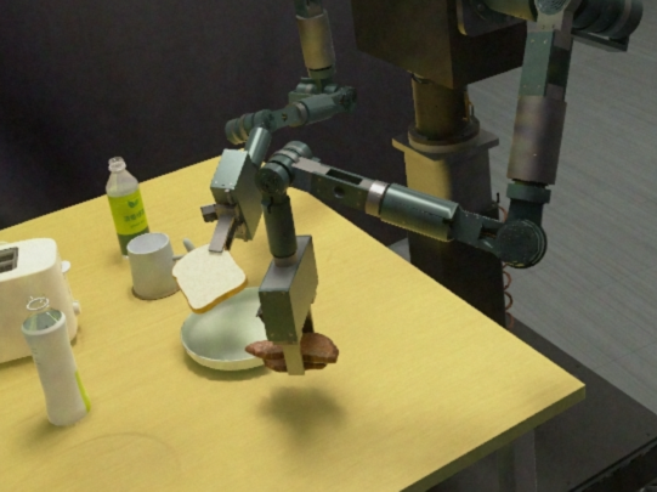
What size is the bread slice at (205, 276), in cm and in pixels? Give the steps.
True size ≈ 9.6 cm
Edge pixels: (182, 291), (234, 260)
Apparent size = √((234 - 182)² + (291 - 260)²) = 61 px
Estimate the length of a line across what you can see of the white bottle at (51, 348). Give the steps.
True size ≈ 21.2 cm
Edge pixels: (34, 292), (73, 422)
Apparent size = √((73 - 34)² + (422 - 292)²) = 136 px
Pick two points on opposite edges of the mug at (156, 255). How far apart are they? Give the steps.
True size ≈ 11.9 cm
Edge pixels: (153, 232), (163, 293)
Apparent size = √((163 - 153)² + (293 - 232)²) = 62 px
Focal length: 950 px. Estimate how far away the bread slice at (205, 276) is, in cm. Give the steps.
Distance from the camera = focal length × true size / apparent size = 950 × 9.6 / 61 = 149.5 cm
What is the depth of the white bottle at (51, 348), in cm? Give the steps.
Distance from the camera = focal length × true size / apparent size = 950 × 21.2 / 136 = 148.1 cm
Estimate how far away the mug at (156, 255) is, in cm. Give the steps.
Distance from the camera = focal length × true size / apparent size = 950 × 11.9 / 62 = 182.3 cm
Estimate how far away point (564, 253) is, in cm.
314.1
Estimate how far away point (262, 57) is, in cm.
278.3
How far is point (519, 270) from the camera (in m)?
3.076
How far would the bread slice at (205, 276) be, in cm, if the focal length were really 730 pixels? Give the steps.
Distance from the camera = focal length × true size / apparent size = 730 × 9.6 / 61 = 114.9 cm
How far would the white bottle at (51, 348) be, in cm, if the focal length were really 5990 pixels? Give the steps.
Distance from the camera = focal length × true size / apparent size = 5990 × 21.2 / 136 = 933.7 cm
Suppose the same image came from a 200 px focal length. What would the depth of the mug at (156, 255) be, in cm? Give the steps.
Distance from the camera = focal length × true size / apparent size = 200 × 11.9 / 62 = 38.4 cm
